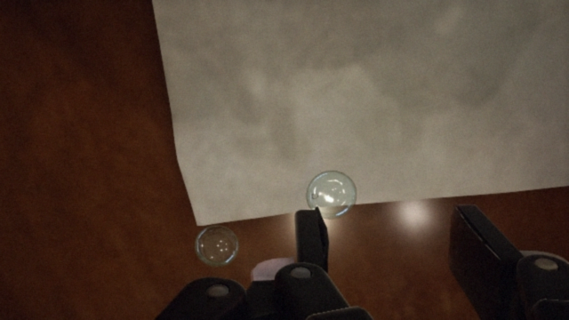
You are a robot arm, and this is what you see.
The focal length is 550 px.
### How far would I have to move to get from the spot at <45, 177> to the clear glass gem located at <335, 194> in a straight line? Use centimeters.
11.3 centimeters

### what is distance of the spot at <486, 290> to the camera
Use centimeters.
13.9 centimeters

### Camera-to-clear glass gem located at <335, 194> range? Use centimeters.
21.0 centimeters

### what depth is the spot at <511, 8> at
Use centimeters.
20.1 centimeters

